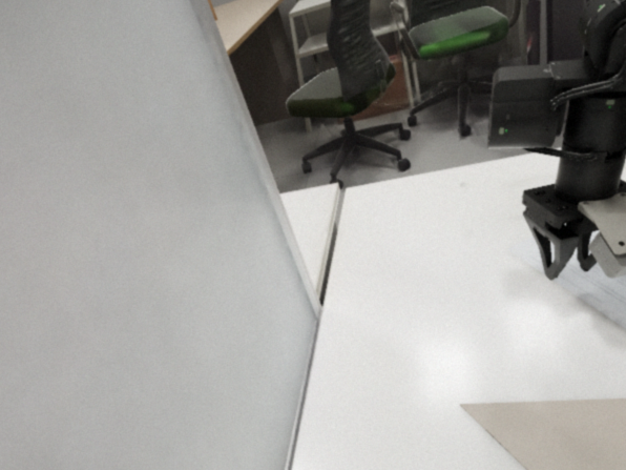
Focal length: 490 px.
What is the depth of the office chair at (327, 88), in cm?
240.2
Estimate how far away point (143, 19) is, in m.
0.35
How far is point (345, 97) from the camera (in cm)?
220.9
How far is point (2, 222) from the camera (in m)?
0.22
